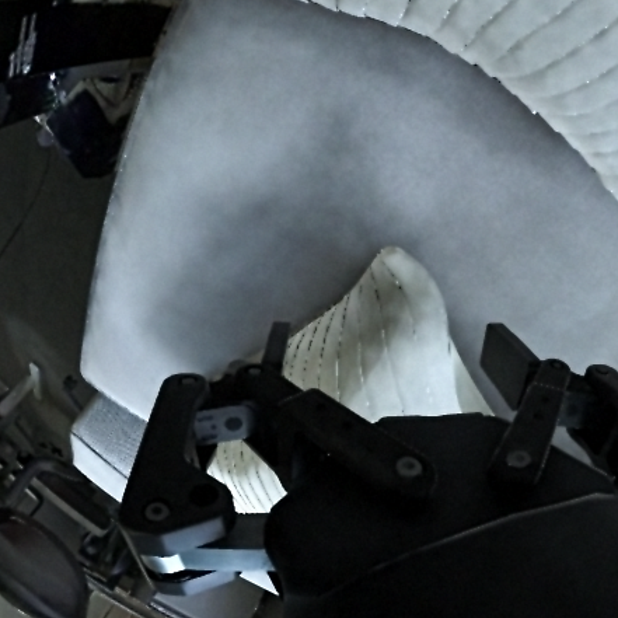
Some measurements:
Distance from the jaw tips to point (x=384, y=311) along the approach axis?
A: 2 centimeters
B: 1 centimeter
B
